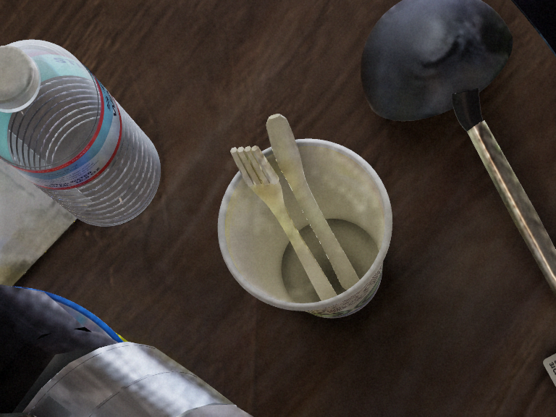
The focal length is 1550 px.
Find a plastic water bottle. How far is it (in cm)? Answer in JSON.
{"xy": [85, 156], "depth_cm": 78.4}
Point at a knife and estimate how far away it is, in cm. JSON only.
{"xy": [284, 150], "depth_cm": 77.8}
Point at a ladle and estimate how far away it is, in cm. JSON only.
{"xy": [408, 68], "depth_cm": 83.2}
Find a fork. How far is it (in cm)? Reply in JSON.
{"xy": [272, 192], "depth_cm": 78.6}
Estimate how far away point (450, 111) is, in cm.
89.4
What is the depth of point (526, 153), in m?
0.882
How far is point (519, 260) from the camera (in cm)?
86.8
